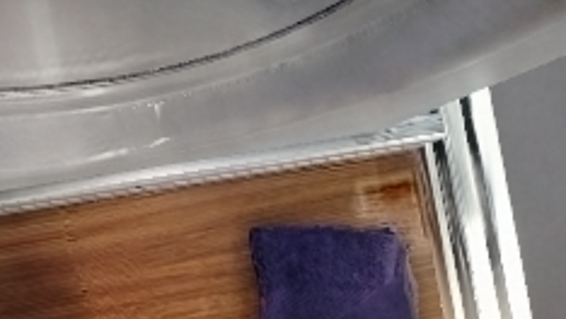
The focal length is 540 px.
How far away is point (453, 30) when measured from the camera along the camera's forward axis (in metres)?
0.201

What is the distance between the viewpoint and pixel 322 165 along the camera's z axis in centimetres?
38.4

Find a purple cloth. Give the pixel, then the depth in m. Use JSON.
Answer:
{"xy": [349, 281], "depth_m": 0.368}

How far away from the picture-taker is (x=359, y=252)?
0.377 m

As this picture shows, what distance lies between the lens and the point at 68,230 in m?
0.322

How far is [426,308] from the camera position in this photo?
39.3 cm

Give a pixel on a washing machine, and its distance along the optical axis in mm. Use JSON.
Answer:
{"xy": [417, 54], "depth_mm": 214}

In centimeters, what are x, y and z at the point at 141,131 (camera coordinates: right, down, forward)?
(-7.0, -1.3, 26.2)

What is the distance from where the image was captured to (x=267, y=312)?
1.137 ft

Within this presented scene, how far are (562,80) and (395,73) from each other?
1.553 ft

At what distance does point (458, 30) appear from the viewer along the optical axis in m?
0.200

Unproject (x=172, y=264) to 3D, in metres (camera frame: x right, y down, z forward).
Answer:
(-0.072, 0.069, 0.340)

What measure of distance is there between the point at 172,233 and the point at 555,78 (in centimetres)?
46.6

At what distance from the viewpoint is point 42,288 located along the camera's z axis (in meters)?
0.312
